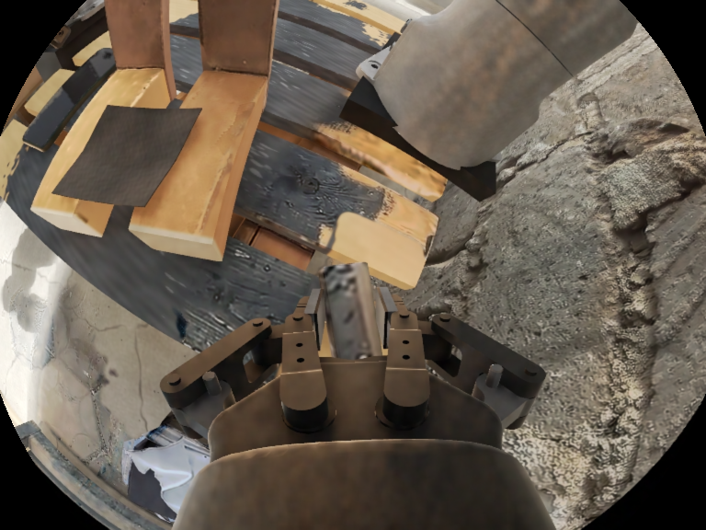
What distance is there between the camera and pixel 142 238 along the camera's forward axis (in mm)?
128

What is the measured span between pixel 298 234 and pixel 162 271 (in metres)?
0.110

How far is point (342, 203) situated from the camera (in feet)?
0.690

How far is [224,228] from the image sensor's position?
0.160m

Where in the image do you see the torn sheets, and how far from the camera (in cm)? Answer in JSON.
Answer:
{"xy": [153, 480], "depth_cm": 21.0}

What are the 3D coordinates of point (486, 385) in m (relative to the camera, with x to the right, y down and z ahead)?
(0.047, 0.042, 0.076)

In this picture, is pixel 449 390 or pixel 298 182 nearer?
pixel 449 390

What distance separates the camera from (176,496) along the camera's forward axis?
0.697ft

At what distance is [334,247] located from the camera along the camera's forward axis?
0.200 metres

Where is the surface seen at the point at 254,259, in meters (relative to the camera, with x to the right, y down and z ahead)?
(-0.072, -0.004, 0.179)

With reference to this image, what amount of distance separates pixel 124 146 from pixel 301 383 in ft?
0.627

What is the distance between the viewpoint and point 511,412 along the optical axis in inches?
2.42

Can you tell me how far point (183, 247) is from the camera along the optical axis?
139 millimetres

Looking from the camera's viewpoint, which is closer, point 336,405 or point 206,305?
point 336,405

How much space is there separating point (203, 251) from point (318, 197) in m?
0.101

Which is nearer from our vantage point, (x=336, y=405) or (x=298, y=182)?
(x=336, y=405)

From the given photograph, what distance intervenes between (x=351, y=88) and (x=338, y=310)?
275 mm

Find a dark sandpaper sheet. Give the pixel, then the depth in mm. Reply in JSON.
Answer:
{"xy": [128, 176], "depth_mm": 114}

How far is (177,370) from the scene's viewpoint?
0.235ft
